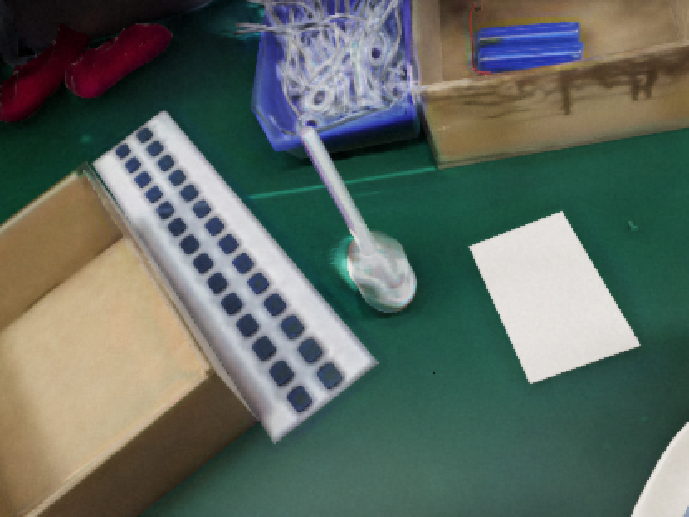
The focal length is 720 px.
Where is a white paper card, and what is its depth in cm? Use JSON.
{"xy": [543, 298], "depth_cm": 41.2}
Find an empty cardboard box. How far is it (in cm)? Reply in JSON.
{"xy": [22, 343], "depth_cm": 53.0}
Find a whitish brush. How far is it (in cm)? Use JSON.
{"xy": [369, 250], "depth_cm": 40.4}
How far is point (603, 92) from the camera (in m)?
0.427
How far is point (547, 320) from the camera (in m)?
0.405
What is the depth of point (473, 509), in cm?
36.8
